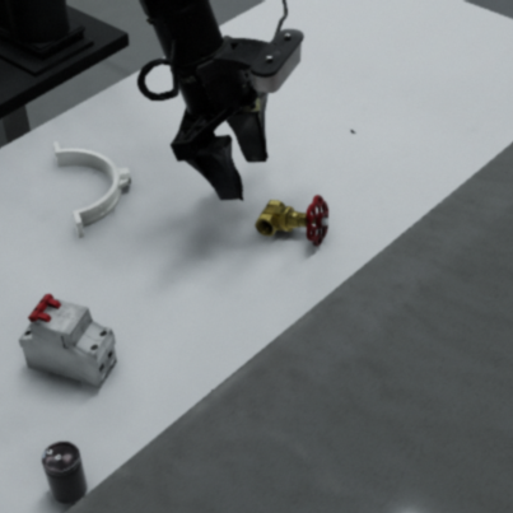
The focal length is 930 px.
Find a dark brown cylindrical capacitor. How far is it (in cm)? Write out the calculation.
Position in the image: (64, 462)
Endpoints: (57, 441), (72, 503)
Size in pixels = √((72 - 57)² + (503 - 441)²) = 64 px
Real size ≈ 5.3 cm
Depth = focal length × real size / size in pixels = 930 × 5.3 / 64 = 77.0 cm
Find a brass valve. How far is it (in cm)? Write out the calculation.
Position in the image: (274, 214)
Endpoints: (263, 208), (328, 223)
Size in pixels = √((328 - 263)² + (223 - 208)²) = 67 px
Real size ≈ 7.2 cm
Depth = focal length × real size / size in pixels = 930 × 7.2 / 67 = 99.9 cm
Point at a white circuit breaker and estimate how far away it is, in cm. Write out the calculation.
Position in the image: (64, 348)
Endpoints: (28, 327), (117, 358)
Size in pixels = √((117 - 28)² + (358 - 327)²) = 94 px
Real size ≈ 8.6 cm
Depth = focal length × real size / size in pixels = 930 × 8.6 / 94 = 85.1 cm
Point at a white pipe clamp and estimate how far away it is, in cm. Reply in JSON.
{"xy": [71, 158], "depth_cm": 104.7}
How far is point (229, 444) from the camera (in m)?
0.667
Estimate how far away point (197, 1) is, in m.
0.818
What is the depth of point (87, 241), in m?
0.966
